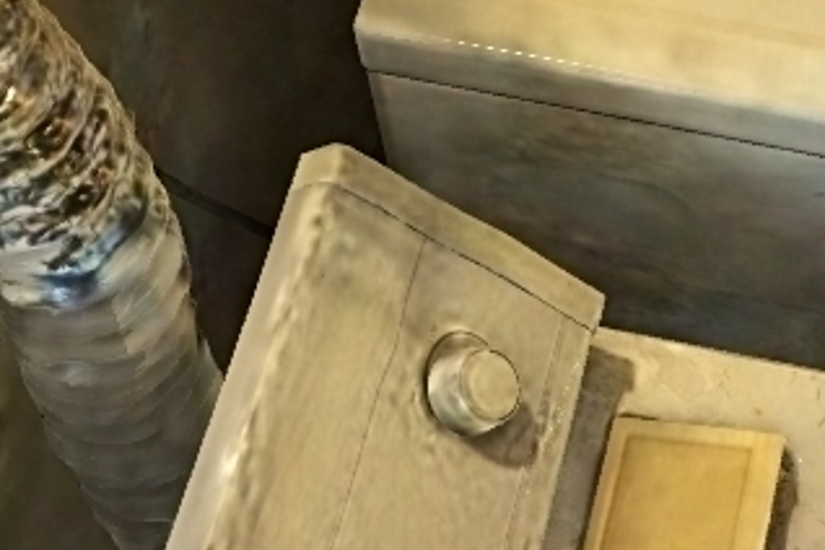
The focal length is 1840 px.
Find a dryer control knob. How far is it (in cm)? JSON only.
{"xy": [478, 374], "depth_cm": 83.8}
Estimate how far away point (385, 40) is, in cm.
98.4
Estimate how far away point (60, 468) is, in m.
1.389
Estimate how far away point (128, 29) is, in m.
1.362
